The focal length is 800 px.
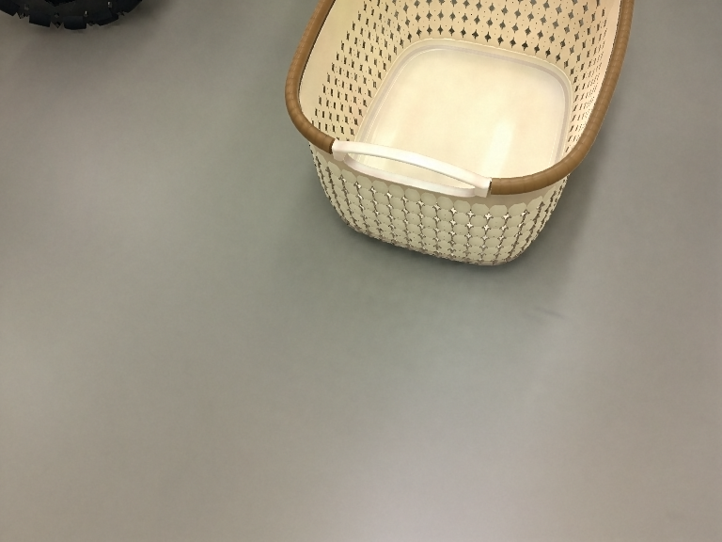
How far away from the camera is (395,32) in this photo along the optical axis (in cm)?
78.2

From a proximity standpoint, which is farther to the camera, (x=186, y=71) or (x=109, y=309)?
(x=186, y=71)

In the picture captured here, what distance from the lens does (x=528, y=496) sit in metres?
0.589

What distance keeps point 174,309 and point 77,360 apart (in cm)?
8.9

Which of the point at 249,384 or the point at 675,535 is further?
the point at 249,384

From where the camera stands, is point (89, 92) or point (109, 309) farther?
point (89, 92)

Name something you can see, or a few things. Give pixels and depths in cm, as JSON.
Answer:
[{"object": "beige basket", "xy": [443, 165], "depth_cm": 53.5}]

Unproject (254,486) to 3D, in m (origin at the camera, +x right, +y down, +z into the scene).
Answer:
(-0.080, 0.162, 0.605)

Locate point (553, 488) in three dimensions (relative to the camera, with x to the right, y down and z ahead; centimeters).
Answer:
(14.1, 16.0, 59.0)

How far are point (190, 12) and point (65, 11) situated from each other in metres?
0.129

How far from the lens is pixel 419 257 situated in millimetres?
696

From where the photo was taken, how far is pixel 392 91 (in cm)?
78.8

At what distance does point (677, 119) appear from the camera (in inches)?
29.69

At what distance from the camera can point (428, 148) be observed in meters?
0.742

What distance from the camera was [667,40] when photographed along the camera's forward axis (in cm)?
80.4

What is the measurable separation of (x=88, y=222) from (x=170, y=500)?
27.6 centimetres

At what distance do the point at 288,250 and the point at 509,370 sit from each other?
0.713 feet

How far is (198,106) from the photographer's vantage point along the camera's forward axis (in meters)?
0.800
